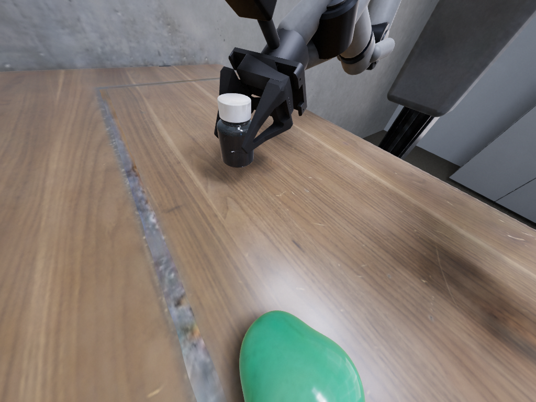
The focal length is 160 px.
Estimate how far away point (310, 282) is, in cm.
17.4
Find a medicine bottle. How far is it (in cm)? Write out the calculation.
Location: (231, 153)
Edge pixels: (233, 122), (237, 167)
Apparent size = √((237 - 233)² + (167 - 122)²) = 45 px
True size ≈ 5.9 cm
Depth = focal length · true size / apparent size = 160 · 5.9 / 45 = 21.0 cm
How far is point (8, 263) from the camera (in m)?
0.161
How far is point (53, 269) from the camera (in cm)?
16.1
